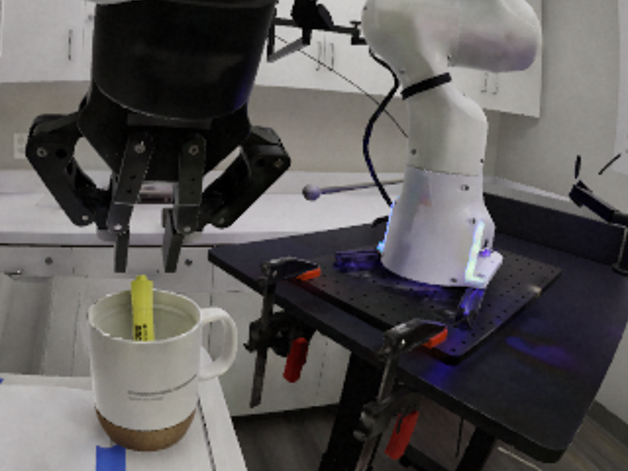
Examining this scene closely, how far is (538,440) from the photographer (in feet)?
1.073

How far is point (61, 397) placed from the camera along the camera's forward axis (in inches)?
13.20

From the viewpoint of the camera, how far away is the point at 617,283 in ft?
2.385

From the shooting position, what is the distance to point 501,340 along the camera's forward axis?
504 mm

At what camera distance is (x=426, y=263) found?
1.845 ft

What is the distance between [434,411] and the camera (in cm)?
190.4

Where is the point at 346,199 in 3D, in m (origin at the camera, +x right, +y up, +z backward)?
(0.151, 0.165, -2.020)

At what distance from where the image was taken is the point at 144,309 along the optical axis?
0.322 metres

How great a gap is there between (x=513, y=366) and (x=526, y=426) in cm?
10.9

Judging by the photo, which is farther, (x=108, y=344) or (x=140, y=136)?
(x=108, y=344)

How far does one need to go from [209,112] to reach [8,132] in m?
1.835

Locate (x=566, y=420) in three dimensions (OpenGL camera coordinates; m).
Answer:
(0.251, -0.176, -0.351)

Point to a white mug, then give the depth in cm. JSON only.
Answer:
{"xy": [154, 373], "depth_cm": 27.7}

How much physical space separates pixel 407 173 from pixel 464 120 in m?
0.108

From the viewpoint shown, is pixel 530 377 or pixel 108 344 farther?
pixel 530 377

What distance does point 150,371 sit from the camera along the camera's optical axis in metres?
0.275

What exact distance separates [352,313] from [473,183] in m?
0.227

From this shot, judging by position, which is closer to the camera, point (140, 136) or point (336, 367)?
point (140, 136)
